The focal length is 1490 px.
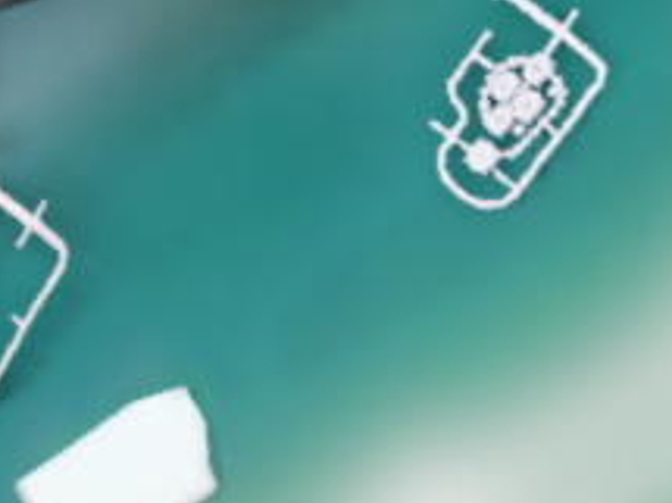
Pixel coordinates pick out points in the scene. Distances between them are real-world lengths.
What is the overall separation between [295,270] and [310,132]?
0.123 feet

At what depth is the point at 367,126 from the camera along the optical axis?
15.54 inches

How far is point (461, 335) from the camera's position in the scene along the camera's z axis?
0.374m

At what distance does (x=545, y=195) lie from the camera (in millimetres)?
375

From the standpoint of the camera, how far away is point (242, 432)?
387mm

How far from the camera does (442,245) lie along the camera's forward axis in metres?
0.381

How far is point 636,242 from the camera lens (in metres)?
0.365

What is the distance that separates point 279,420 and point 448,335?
49mm

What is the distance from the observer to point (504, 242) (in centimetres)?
37.6

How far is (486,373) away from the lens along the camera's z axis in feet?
1.215

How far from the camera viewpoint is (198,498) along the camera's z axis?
38.6 centimetres

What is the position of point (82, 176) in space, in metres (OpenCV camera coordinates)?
(-0.071, -0.021, 0.419)

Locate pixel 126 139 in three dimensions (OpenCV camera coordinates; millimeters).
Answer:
(-58, -32, 417)

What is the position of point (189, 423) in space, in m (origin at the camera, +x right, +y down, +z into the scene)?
(-0.038, 0.044, 0.391)
